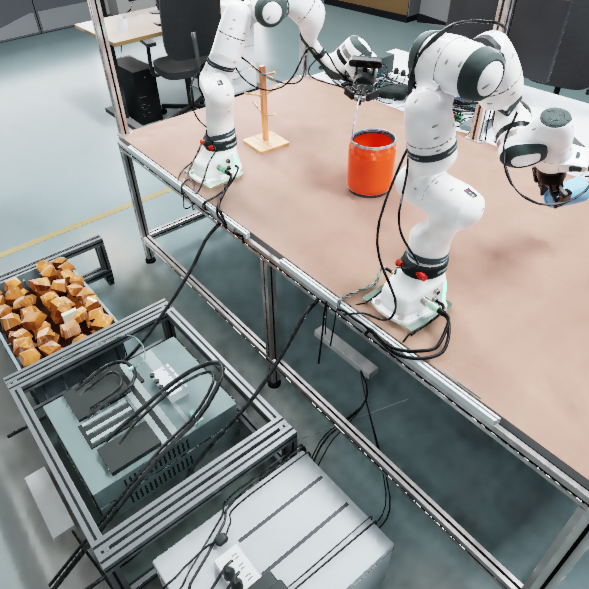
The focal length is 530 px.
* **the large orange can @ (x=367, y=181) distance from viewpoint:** 6.5 feet.
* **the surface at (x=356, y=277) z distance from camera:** 5.5 feet.
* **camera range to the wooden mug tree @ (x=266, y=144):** 7.8 feet.
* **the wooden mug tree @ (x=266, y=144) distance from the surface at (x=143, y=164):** 1.9 feet.
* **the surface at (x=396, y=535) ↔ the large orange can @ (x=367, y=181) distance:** 4.1 feet.
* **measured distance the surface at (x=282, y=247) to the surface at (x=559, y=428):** 3.2 feet.
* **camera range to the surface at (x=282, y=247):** 5.9 feet.
